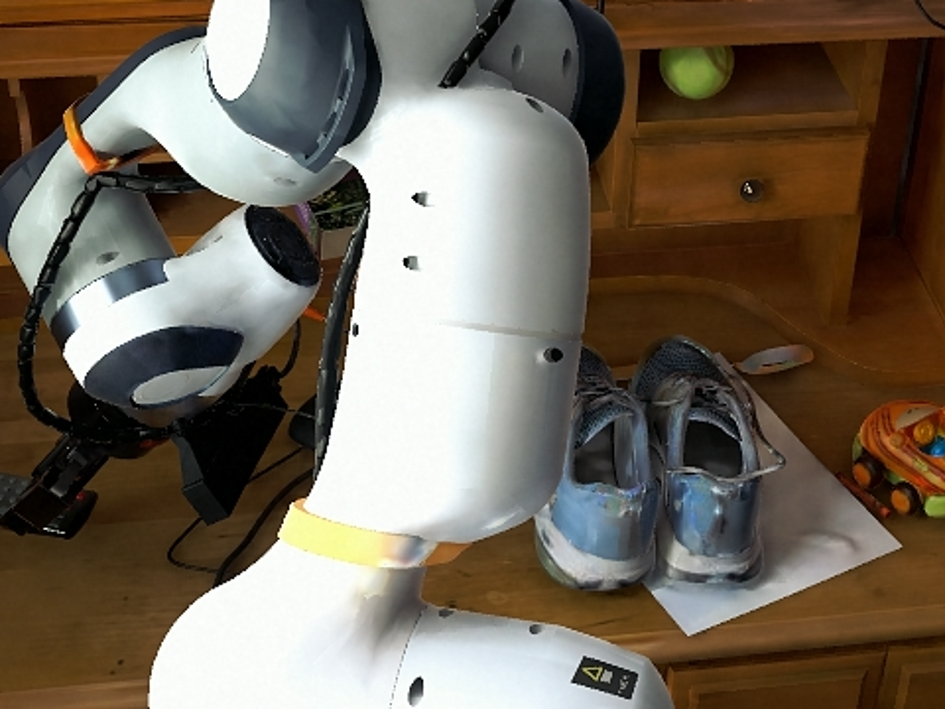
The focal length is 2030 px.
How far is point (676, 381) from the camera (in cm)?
168.3
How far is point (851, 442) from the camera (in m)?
1.778
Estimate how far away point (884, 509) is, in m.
1.696
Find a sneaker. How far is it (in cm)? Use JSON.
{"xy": [695, 392], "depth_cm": 164.9}
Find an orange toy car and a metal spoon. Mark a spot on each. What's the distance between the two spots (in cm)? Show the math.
Orange toy car: pixel (898, 450), depth ≈ 169.6 cm
Metal spoon: pixel (780, 357), depth ≈ 185.9 cm
Difference in the image plane ≈ 11.6 cm
Depth difference = 185.9 − 169.6 = 16.3 cm
Distance = √(difference in the image plane² + depth difference²) = √(11.6² + 16.3²) = 20.0 cm
